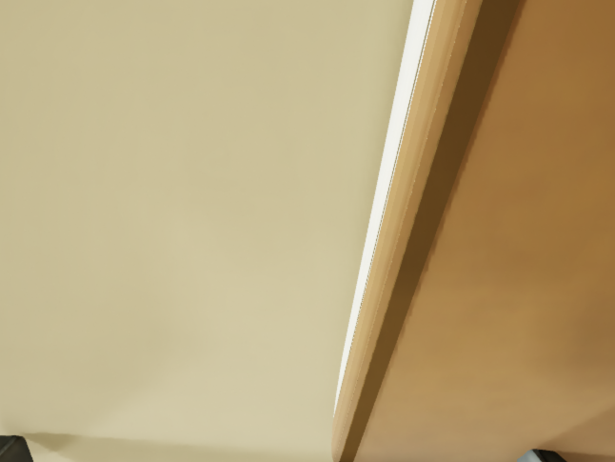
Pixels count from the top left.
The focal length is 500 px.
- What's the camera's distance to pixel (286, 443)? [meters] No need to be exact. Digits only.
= 0.09
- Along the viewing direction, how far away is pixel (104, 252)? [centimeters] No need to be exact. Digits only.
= 6
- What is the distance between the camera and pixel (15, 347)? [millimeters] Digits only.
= 74
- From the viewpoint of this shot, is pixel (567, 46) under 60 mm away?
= Yes.
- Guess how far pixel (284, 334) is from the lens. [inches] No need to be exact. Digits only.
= 3
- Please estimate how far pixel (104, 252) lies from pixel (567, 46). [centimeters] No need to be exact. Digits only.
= 5
